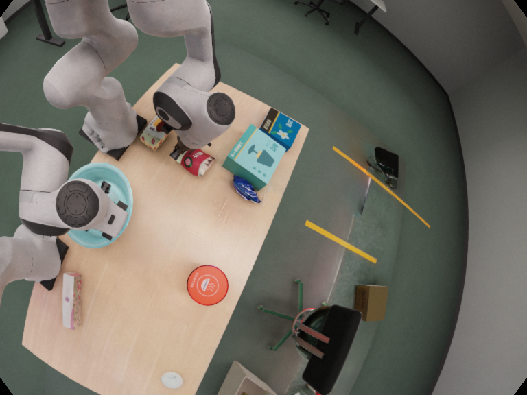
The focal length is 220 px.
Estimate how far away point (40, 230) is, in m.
0.22
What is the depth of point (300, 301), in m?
1.34
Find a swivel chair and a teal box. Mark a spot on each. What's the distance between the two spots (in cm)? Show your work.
Swivel chair: pixel (334, 330), depth ≈ 57.6 cm
Teal box: pixel (232, 169), depth ≈ 71.4 cm
Gap across the image ≈ 60.3 cm
Depth gap = 71.4 − 57.6 = 13.8 cm
Total distance = √(gap across the image² + depth gap²) = √(60.3² + 13.8²) = 61.9 cm
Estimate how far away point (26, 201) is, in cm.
19.9
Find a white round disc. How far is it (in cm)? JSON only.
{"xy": [169, 381], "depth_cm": 49.5}
